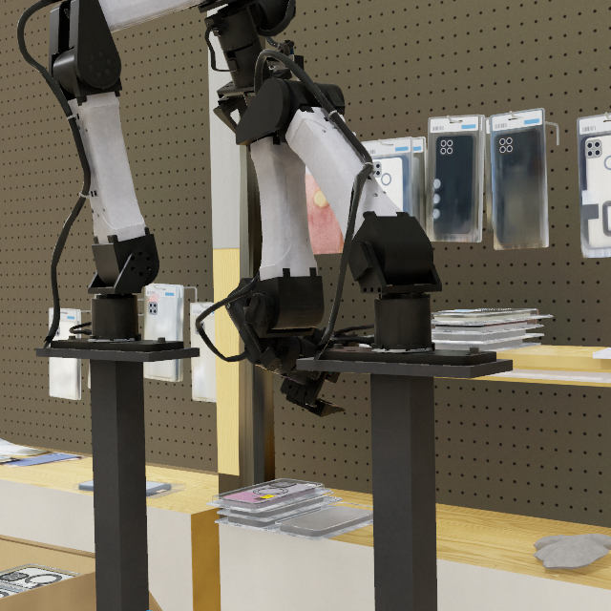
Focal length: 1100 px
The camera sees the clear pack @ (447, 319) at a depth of 1.52 metres.
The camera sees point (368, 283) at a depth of 1.19 metres.
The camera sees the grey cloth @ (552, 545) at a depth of 1.43 metres.
